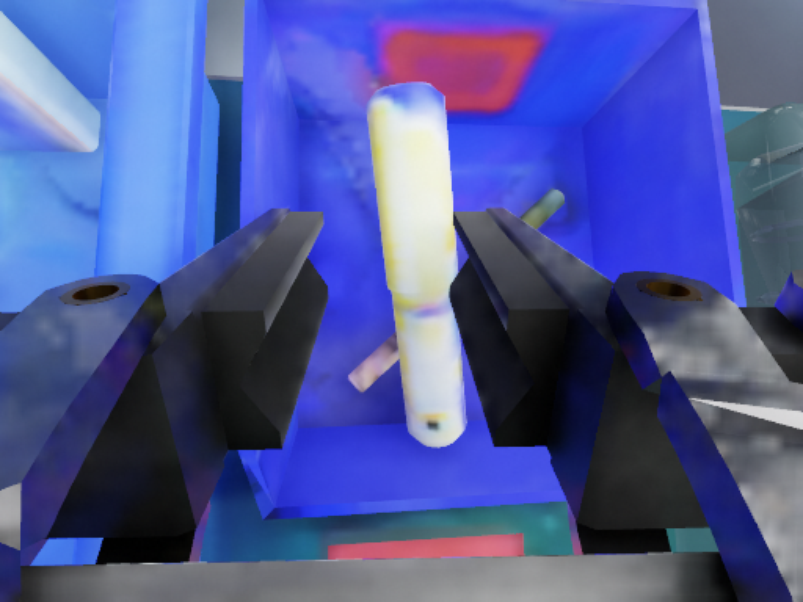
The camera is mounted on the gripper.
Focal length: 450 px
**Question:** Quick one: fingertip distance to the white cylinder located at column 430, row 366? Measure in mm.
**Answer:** 38 millimeters.

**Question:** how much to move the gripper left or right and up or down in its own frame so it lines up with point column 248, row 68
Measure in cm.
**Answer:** Left: 3.2 centimeters / up: 4.1 centimeters.

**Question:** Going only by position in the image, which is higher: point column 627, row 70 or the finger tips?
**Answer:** Point column 627, row 70.

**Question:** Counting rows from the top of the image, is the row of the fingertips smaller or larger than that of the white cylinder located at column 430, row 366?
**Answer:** Smaller.

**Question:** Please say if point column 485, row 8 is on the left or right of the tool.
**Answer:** Right.

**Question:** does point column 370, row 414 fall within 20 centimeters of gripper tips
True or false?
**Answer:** True.

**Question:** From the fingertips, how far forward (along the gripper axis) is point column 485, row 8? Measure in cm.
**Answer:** 3.6 centimeters.

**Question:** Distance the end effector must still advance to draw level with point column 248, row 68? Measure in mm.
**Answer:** 16 millimeters.

